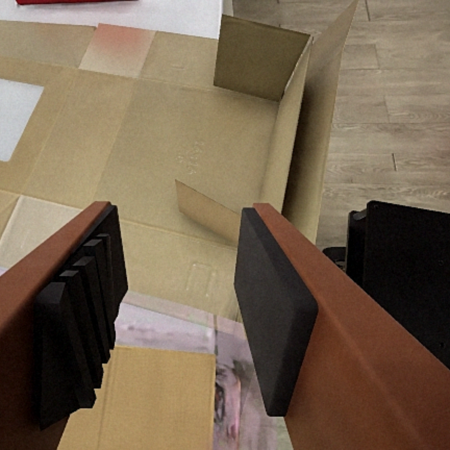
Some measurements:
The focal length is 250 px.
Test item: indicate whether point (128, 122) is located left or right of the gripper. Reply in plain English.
For alignment with point (128, 122), the direction of travel is left.
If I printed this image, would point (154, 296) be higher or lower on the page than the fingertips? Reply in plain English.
In the image, point (154, 296) appears lower than the fingertips.
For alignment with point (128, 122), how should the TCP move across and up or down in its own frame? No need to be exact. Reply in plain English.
To center point (128, 122) on the tool axis, the gripper moves 6 cm to the left and 2 cm up.
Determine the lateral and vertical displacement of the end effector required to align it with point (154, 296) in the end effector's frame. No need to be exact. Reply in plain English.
The sideways and vertical offset from the gripper's axis to point (154, 296) is 3 cm to the left and 11 cm down.
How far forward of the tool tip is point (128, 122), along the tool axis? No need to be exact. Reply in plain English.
Moving straight along its axis, the tool tip reaches the level of point (128, 122) after 23 cm.
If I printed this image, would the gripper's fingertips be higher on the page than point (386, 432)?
Yes.
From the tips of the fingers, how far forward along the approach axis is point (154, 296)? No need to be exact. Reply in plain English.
The along-axis distance from the fingertips to point (154, 296) works out to 11 cm.
